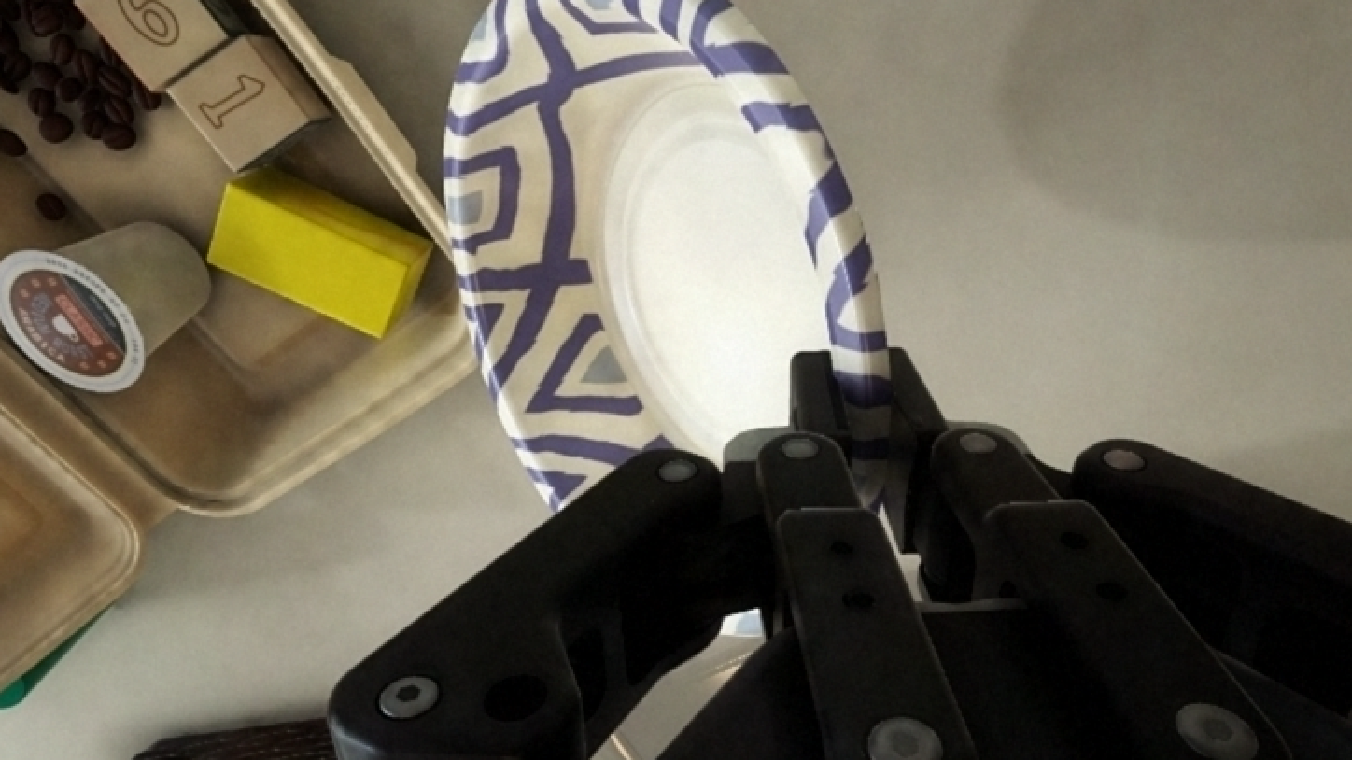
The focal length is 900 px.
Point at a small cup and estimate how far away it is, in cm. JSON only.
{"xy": [58, 320], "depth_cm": 28.8}
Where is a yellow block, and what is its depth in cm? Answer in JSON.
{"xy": [372, 267], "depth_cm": 29.8}
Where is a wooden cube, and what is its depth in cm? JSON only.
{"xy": [170, 2], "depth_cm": 26.4}
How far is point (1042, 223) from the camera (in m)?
0.333
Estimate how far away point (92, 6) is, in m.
0.261
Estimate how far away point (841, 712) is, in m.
0.075
